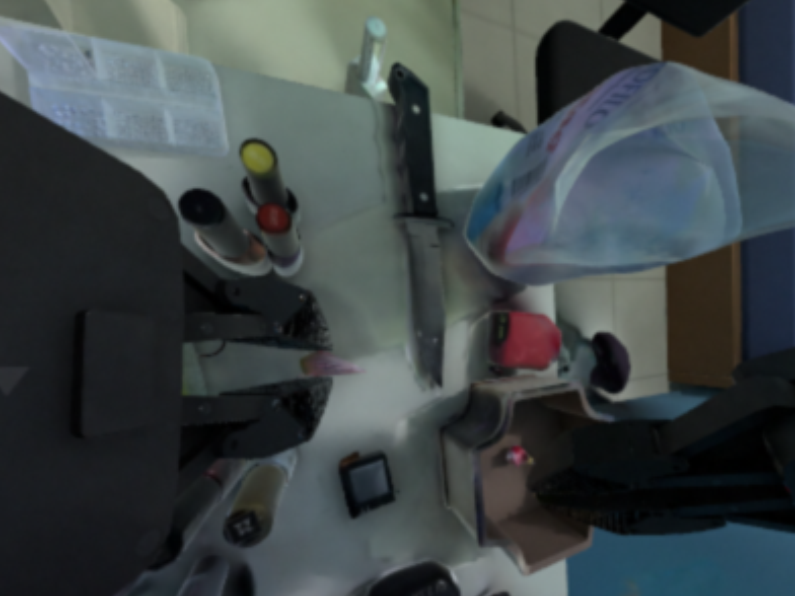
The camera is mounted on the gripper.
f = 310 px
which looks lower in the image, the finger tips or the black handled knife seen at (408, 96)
The finger tips
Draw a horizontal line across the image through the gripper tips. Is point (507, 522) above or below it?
Below
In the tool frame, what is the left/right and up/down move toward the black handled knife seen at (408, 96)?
4.8cm right and 19.5cm up
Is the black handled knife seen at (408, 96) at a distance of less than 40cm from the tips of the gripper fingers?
Yes
